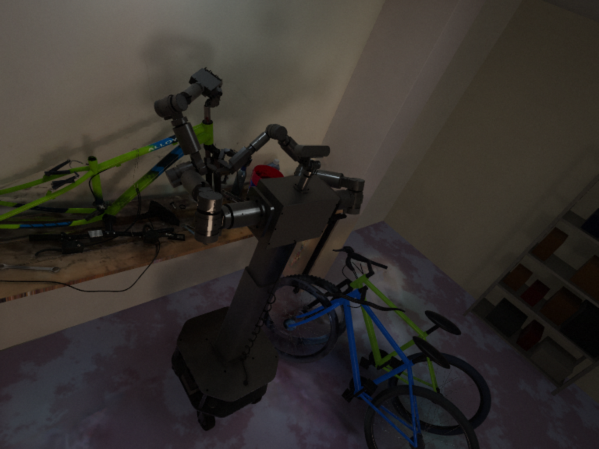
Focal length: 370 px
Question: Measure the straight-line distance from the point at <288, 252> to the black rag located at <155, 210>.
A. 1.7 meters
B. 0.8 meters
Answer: B

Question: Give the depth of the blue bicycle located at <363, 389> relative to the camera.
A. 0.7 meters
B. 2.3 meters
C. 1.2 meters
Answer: B

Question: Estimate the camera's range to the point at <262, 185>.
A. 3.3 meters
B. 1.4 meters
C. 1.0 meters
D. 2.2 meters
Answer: B

